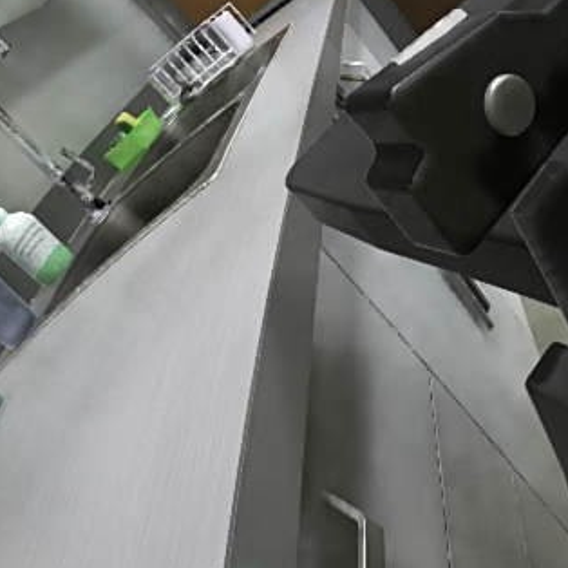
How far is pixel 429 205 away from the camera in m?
0.076

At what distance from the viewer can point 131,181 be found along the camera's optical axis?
111.7 centimetres

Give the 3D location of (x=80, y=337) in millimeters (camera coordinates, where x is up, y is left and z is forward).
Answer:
(-45, 194, 542)

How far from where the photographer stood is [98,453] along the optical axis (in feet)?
1.085

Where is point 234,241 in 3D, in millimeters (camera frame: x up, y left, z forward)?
(30, 34, 410)

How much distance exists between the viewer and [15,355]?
75.8 centimetres

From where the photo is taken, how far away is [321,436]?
13.06 inches

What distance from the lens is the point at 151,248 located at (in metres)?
0.571

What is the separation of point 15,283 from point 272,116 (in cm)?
60.5

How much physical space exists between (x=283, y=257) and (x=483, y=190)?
27.2 cm

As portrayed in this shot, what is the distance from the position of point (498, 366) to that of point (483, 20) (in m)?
0.784

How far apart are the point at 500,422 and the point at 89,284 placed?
0.515 metres

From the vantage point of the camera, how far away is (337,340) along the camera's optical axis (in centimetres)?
41.2

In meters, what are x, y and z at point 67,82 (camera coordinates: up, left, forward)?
(0.532, 0.564, 1.426)

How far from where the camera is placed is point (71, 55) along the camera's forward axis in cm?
149.6

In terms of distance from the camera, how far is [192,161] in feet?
3.061

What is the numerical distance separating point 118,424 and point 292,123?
1.056 feet

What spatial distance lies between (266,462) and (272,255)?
0.138 meters
